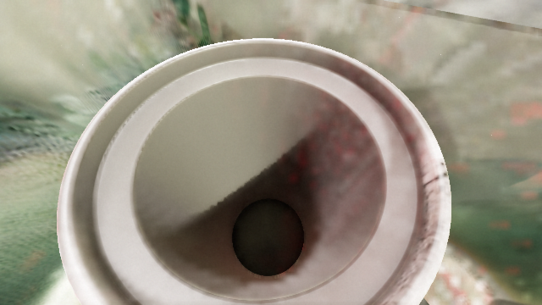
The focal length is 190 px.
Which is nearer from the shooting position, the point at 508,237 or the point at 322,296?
the point at 322,296

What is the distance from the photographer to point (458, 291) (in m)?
0.14

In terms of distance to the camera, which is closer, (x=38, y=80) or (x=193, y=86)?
(x=193, y=86)

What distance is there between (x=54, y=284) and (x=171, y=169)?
172mm

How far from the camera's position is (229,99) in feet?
0.25

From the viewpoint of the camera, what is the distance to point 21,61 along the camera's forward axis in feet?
0.30

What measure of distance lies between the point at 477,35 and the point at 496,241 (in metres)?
0.13

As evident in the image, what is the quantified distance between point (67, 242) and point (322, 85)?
73 millimetres

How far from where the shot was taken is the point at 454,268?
147 millimetres

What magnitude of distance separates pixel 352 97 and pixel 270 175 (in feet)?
0.29

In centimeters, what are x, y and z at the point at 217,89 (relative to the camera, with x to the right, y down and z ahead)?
(-2.0, -2.3, 7.0)

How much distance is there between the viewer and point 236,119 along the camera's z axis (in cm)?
8.6

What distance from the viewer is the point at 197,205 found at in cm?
9.1

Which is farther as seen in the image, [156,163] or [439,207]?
[156,163]

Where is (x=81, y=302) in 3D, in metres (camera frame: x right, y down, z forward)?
(-0.027, 0.021, 0.027)

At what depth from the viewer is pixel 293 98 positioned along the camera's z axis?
76 millimetres

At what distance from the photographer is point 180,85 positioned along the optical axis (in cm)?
6.4

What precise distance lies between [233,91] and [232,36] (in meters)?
0.06

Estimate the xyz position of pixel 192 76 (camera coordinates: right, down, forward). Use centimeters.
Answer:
(-2.7, -2.6, 6.6)

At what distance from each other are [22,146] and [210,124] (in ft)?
0.36

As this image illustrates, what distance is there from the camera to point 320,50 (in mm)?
62

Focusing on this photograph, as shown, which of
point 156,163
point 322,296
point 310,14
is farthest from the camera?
point 310,14

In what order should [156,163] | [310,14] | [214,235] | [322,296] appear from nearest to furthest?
[322,296] < [156,163] < [310,14] < [214,235]
